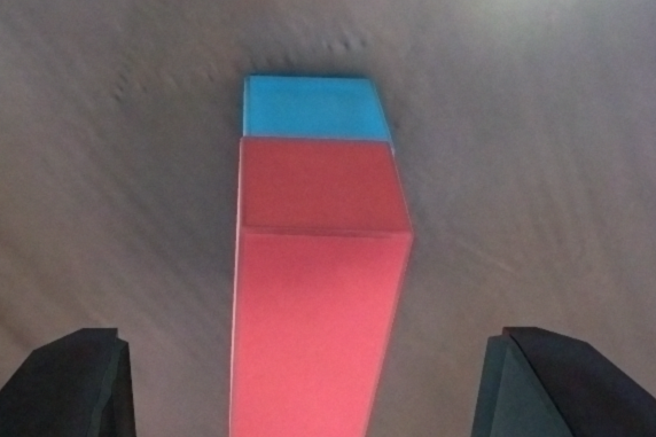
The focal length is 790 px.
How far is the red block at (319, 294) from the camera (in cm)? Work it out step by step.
True size ≈ 2.9 cm
Edge pixels: (233, 291), (398, 298)
Size in pixels = √((398 − 233)² + (298 − 291)²) = 165 px
Depth = focal length × true size / size in pixels = 790 × 2.9 / 165 = 13.9 cm
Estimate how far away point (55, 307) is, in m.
0.22
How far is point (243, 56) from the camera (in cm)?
16.7
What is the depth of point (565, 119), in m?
0.18
